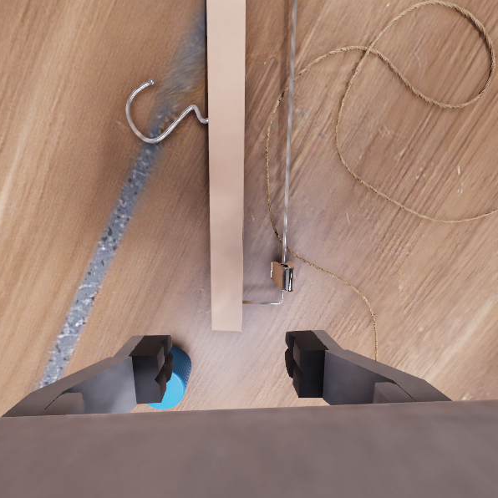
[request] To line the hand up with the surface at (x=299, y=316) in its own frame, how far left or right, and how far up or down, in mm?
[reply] 71 right / 34 down
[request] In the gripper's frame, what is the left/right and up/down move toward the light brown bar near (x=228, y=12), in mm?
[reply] 1 right / 201 up
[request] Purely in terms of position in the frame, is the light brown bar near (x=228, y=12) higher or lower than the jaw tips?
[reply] higher
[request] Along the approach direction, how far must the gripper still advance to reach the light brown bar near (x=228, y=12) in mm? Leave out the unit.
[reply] 93
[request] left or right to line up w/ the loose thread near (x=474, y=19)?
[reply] right
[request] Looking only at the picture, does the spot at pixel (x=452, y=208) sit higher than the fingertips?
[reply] yes
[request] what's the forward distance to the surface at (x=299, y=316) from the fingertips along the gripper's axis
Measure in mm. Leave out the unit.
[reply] 113
